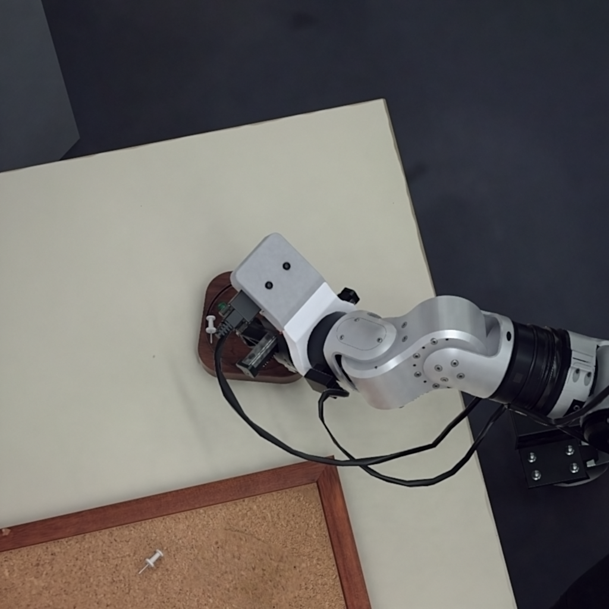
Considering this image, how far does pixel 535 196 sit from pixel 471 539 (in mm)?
1070

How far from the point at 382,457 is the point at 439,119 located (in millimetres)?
1241

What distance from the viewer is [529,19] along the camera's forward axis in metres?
2.66

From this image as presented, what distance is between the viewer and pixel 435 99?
8.579ft

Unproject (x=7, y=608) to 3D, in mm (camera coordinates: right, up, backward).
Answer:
(-221, -227, -1512)

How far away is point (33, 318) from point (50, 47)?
850 millimetres

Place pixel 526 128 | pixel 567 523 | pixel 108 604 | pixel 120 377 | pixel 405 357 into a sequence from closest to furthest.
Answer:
1. pixel 405 357
2. pixel 108 604
3. pixel 120 377
4. pixel 567 523
5. pixel 526 128

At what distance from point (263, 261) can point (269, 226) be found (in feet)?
0.65

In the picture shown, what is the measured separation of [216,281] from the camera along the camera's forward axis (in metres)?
1.63

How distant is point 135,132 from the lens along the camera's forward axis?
261.1 cm

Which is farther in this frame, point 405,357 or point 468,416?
point 468,416

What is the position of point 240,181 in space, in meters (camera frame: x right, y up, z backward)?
(-0.053, 0.102, -1.682)

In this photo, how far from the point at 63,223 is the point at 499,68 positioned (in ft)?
3.57

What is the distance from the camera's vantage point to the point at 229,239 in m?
1.66

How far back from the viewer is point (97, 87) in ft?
8.67

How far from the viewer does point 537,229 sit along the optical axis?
252.5cm

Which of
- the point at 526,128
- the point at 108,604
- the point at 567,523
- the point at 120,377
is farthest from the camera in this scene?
the point at 526,128

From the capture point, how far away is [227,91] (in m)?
2.63

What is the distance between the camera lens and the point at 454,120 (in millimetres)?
2600

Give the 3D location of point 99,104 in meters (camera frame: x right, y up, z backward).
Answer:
(-0.267, 0.260, -2.632)

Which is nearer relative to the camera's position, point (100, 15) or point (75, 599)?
point (75, 599)

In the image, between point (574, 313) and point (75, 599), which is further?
point (574, 313)

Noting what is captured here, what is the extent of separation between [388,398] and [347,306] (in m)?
0.10
